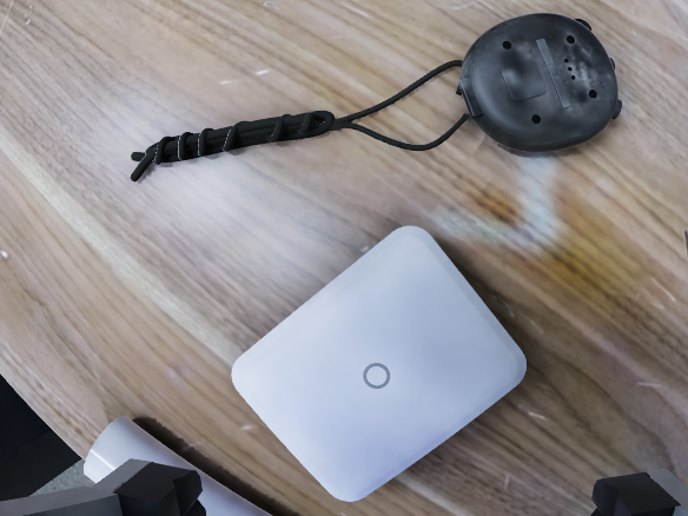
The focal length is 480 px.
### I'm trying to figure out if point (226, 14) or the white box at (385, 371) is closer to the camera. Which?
the white box at (385, 371)

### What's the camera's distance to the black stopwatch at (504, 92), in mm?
176 millimetres

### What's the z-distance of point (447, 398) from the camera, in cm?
17.4 centimetres

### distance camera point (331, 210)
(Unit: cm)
20.5 centimetres

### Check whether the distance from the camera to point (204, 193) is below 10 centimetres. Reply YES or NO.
NO

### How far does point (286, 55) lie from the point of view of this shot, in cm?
20.5 centimetres

